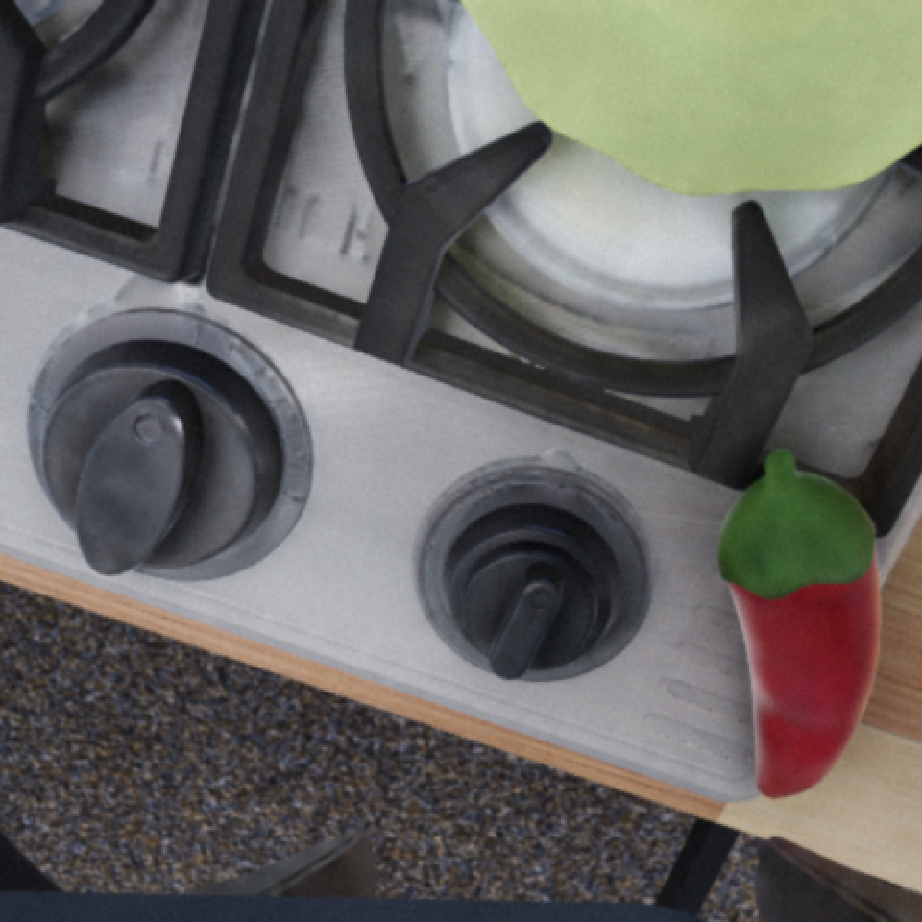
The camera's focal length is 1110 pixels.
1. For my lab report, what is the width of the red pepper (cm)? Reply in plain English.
From the image, the width of the red pepper is estimated at 2.4 cm.
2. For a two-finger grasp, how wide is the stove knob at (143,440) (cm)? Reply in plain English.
The real-world width of the stove knob at (143,440) is close to 4.7 cm.
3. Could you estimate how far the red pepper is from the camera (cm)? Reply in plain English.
The distance between the lens and the red pepper is 19.0 cm.
